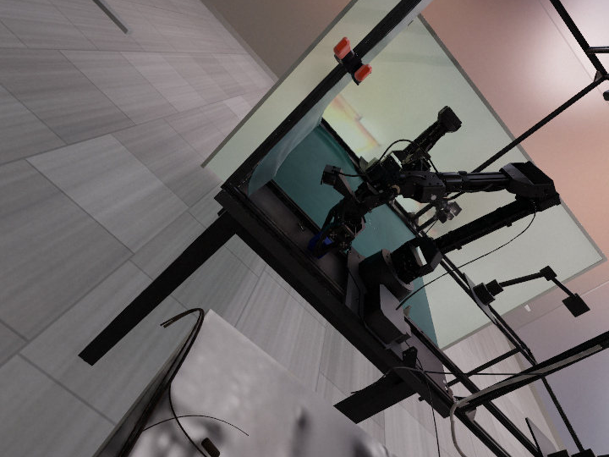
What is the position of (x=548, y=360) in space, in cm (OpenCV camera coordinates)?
(52.7, 28.5, 80.1)

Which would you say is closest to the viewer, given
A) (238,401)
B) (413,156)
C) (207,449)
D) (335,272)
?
(207,449)

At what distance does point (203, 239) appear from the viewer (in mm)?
848

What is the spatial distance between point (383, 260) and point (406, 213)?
1.13 metres

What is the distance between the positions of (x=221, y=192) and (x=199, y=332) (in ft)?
1.00

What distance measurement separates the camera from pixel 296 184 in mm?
1051

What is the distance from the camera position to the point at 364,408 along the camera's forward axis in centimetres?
98.2

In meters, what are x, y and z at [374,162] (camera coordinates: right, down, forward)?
(0.321, -0.301, 1.735)

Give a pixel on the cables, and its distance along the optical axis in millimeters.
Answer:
(161, 396), 421 millimeters

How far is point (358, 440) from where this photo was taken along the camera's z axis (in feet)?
2.07

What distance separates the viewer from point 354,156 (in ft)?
6.16

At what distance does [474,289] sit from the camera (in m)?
1.93

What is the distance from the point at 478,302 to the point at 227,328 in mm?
1602

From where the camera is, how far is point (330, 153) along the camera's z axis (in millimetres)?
1575

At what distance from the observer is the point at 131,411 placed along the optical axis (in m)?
0.40

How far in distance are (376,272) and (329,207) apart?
1.054ft

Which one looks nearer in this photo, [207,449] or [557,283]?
[207,449]

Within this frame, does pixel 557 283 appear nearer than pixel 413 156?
No
